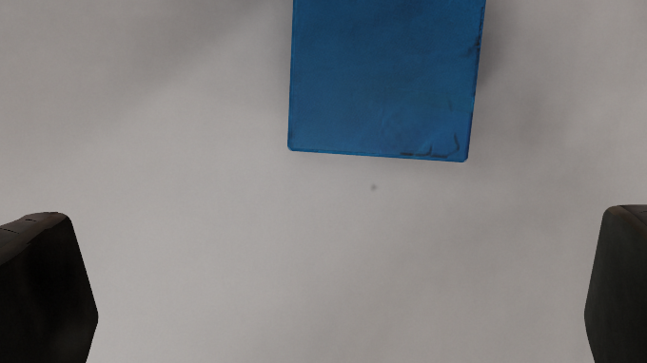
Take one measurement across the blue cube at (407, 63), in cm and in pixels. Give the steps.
True size ≈ 4.9 cm
Edge pixels: (291, 54), (478, 69)
Size in the image = sqrt((478 - 291)^2 + (69 - 54)^2) = 188 px
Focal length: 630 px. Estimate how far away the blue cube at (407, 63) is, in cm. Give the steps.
Depth = focal length * true size / size in the image = 630 * 4.9 / 188 = 16.4 cm
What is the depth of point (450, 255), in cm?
23.2
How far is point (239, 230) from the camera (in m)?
0.227
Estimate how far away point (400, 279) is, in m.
0.234
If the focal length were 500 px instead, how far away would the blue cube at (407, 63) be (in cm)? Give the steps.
Depth = focal length * true size / size in the image = 500 * 4.9 / 188 = 13.0 cm
